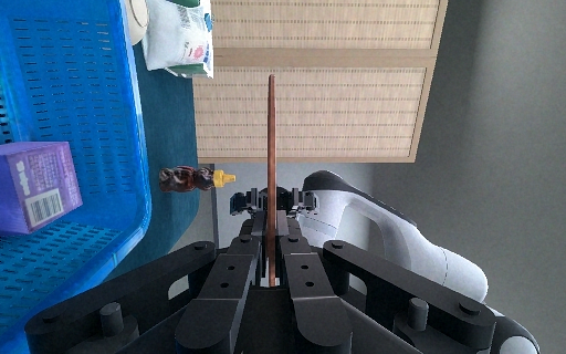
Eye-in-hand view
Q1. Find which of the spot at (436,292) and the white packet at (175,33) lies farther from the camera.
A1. The white packet at (175,33).

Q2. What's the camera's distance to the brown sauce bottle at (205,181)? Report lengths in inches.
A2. 23.0 in.

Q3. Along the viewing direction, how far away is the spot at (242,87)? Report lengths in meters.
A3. 1.209 m.

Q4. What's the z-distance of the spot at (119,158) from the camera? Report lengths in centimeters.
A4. 29.0 cm.

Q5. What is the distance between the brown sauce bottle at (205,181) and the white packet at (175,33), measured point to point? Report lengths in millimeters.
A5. 298 mm.

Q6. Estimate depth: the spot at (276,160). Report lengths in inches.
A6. 52.8 in.

